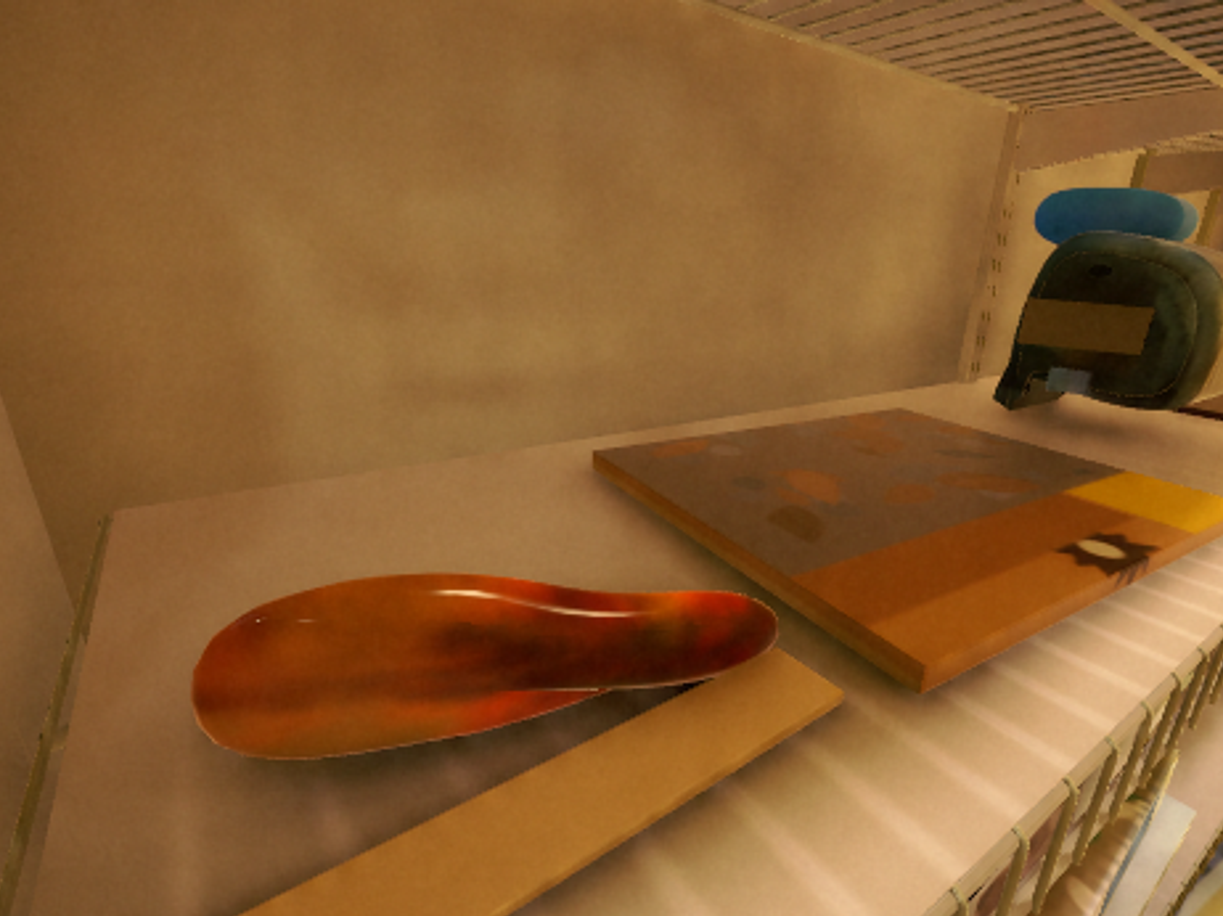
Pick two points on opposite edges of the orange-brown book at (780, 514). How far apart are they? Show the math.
Actual span ≈ 22.6 cm
Opposite edges: (593, 463), (1095, 601)
Span in the image = √((1095 − 593)² + (601 − 463)²) = 521 px
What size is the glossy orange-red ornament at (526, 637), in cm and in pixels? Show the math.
Actual span ≈ 13.1 cm
Opposite edges: (191, 693), (757, 599)
Span in the image = √((757 − 191)² + (693 − 599)²) = 574 px
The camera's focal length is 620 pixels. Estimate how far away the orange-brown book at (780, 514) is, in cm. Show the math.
Distance = focal length × actual span ÷ span in the image = 620 × 22.6 ÷ 521 = 26.9 cm
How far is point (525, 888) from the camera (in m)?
0.116
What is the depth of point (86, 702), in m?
0.161
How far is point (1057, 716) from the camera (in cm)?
17.4
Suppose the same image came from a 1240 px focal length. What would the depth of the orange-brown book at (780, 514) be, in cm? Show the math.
Distance = focal length × actual span ÷ span in the image = 1240 × 22.6 ÷ 521 = 53.8 cm
